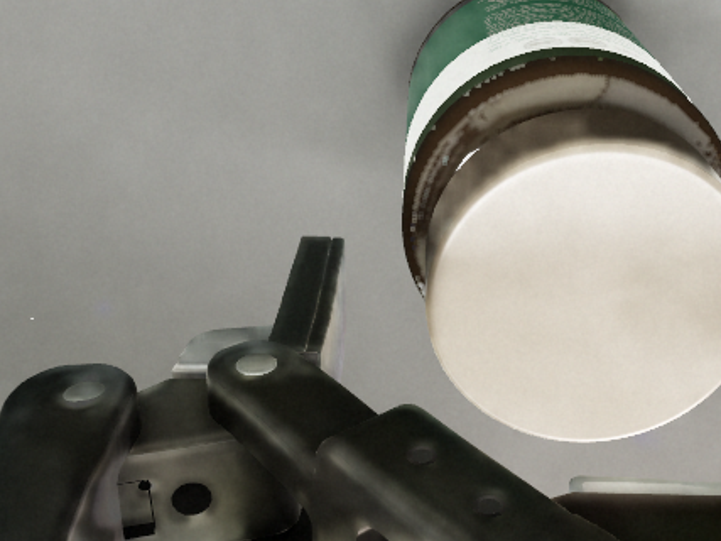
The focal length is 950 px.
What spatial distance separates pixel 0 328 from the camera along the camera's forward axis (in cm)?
29.7

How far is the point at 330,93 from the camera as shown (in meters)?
0.256

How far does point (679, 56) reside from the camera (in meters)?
0.245

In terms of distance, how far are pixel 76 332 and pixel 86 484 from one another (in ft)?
0.687

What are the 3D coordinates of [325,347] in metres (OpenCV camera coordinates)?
(-0.004, 0.010, 0.126)

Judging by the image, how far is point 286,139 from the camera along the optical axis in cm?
26.3

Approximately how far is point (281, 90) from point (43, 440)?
0.557 feet

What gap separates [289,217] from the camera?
10.78 inches

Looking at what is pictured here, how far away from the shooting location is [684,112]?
16.1 cm

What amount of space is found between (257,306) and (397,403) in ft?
0.177

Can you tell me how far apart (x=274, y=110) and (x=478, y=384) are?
4.99 inches

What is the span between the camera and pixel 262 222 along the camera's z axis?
0.903 feet

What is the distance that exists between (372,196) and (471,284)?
123mm

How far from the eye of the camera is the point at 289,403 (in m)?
0.106

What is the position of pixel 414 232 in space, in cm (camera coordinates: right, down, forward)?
(1.0, -0.7, 17.4)

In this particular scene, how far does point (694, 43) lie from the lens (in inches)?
9.58

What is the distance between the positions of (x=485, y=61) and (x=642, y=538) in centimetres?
11.1

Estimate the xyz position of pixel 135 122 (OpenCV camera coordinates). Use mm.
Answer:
(-61, -40, 264)
